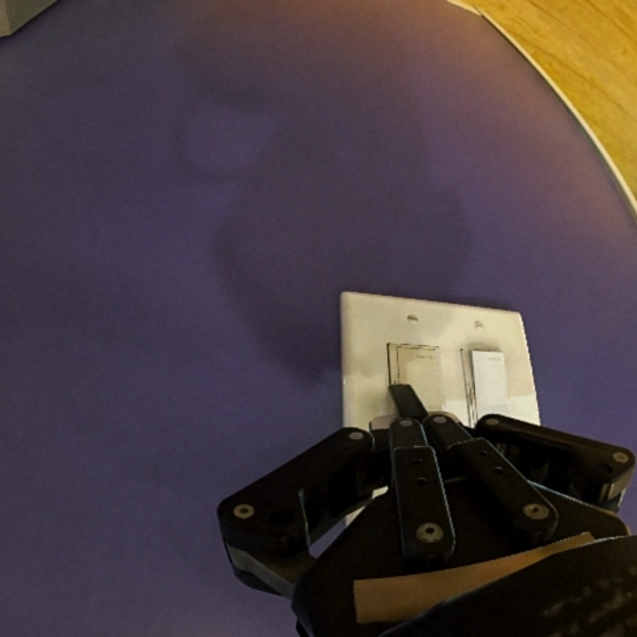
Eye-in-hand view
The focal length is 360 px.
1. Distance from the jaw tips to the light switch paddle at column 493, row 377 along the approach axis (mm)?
23 mm
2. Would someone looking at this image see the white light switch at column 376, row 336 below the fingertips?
Nope
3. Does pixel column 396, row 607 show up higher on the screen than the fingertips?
Nope
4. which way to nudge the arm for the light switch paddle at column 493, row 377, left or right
Right
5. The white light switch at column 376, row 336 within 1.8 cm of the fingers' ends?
Nope
